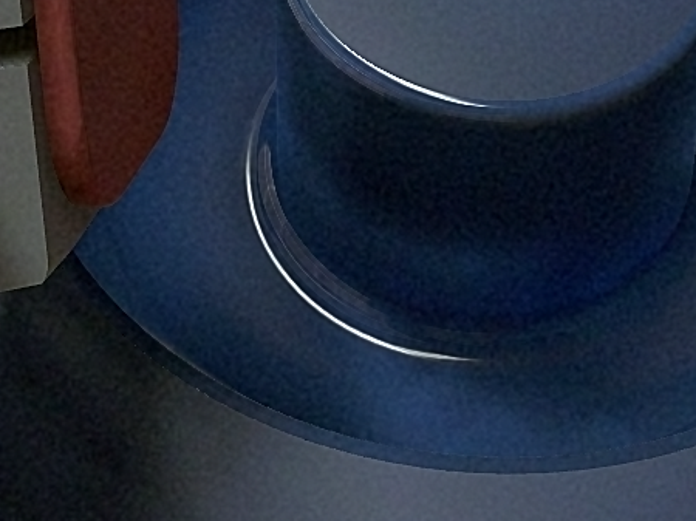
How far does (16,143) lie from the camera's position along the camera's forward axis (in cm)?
11.0

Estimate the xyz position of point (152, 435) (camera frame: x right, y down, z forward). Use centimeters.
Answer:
(-1.7, 1.5, 14.3)

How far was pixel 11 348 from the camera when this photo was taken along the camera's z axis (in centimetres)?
14.9

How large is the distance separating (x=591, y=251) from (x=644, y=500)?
0.109 feet

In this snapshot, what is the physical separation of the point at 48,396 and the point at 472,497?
1.50 inches

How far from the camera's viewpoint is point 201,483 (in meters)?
0.141

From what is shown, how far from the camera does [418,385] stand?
17.2cm

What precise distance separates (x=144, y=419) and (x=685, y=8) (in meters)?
0.062

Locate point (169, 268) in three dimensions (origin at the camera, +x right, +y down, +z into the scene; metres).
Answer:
(-0.019, 0.001, 0.178)

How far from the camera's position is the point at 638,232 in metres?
0.167

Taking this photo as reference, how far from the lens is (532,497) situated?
139mm

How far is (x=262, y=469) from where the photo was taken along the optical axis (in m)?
0.141

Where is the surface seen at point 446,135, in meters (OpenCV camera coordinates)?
(0.009, -0.011, 0.148)

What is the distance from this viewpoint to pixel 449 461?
14.1 cm

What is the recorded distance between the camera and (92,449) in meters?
0.144
